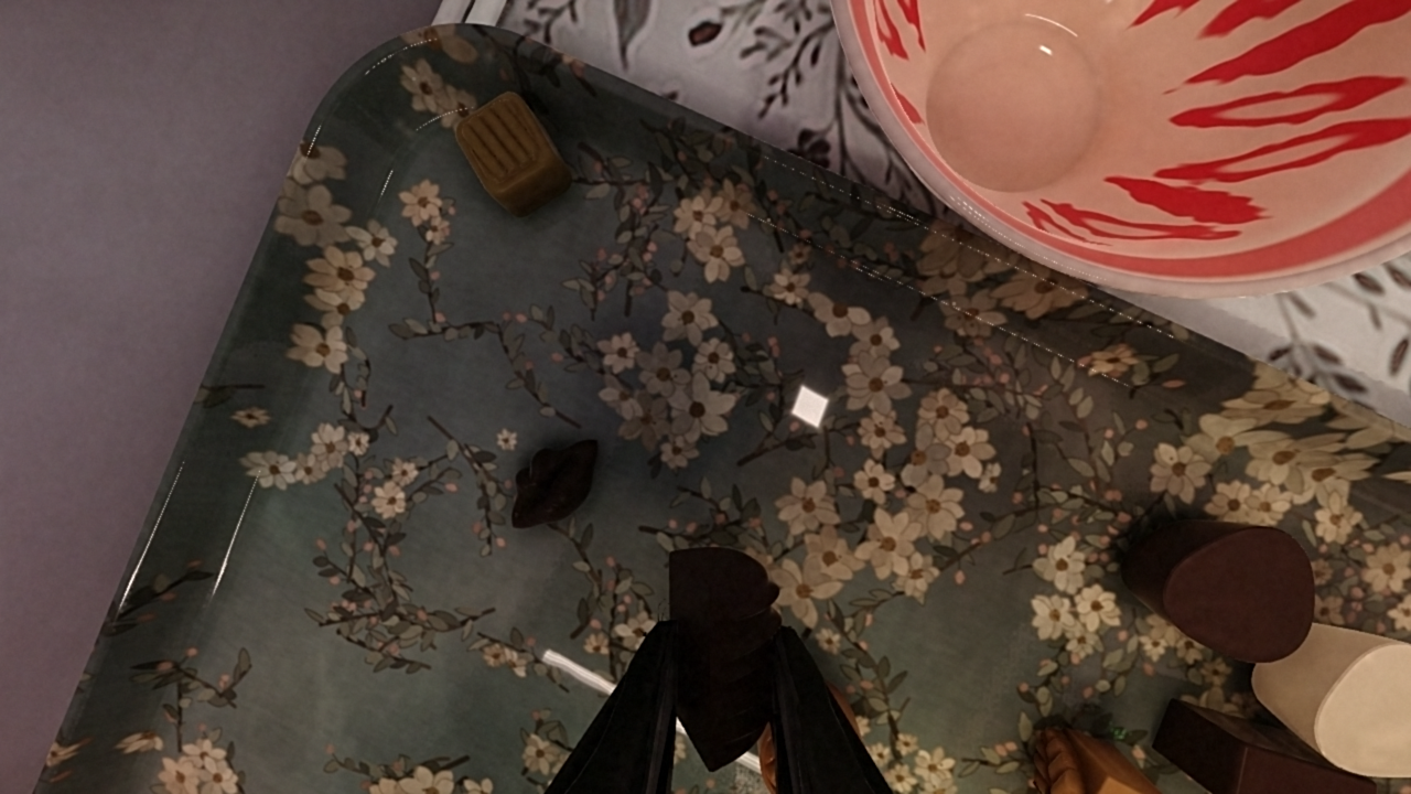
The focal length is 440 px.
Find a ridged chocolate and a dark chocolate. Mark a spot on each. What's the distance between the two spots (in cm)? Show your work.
Ridged chocolate: pixel (509, 152), depth: about 11.3 cm
Dark chocolate: pixel (536, 499), depth: about 12.5 cm
Difference in the image plane: about 9.1 cm
Depth difference = 12.5 - 11.3 = 1.2 cm
Distance = sqrt(difference in the image plane^2 + depth difference^2) = sqrt(9.1^2 + 1.2^2) = 9.2 cm
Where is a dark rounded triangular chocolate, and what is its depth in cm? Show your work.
Pixel: (1232, 614)
Edge pixels: (1208, 648), (1227, 521)
Span in the image = sqrt((1227 - 1208)^2 + (648 - 521)^2) = 128 px
True span: about 3.1 cm
Distance = focal length * true span / span in the image = 440 * 3.1 / 128 = 10.7 cm
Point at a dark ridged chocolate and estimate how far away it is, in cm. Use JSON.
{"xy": [713, 636], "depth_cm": 7.8}
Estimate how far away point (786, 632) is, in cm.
8.7
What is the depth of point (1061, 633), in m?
0.122
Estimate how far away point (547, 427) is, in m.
0.130
